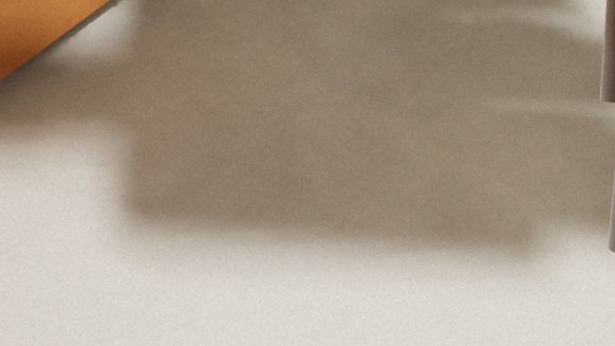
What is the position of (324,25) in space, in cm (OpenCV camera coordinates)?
(0.8, -6.9, 35.4)

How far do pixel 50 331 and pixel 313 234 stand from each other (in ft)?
0.341

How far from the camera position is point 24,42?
1.293 feet

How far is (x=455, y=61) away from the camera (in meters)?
0.305

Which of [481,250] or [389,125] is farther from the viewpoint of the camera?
[389,125]

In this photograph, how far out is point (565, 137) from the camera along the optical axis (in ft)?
0.848

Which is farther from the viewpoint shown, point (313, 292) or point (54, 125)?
point (54, 125)

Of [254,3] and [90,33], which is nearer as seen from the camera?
[254,3]

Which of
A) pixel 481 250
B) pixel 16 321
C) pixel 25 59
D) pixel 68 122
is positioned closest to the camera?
pixel 481 250

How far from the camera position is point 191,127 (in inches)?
13.18

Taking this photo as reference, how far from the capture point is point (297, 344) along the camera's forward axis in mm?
238

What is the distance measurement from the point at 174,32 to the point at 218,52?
41 mm

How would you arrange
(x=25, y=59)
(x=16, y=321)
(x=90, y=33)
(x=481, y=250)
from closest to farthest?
(x=481, y=250), (x=16, y=321), (x=25, y=59), (x=90, y=33)

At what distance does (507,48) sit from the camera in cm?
30.0

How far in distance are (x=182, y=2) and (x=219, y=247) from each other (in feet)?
0.613

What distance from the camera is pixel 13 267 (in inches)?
12.24

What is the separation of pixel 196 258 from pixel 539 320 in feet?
0.410

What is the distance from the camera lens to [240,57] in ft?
1.180

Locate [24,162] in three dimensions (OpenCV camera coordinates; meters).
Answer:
(-0.135, -0.005, 0.361)

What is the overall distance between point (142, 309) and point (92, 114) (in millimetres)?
133

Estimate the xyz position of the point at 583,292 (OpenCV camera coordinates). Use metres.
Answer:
(0.080, 0.034, 0.217)

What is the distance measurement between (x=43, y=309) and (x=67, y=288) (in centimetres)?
1.1

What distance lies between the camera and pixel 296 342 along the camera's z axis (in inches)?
9.40
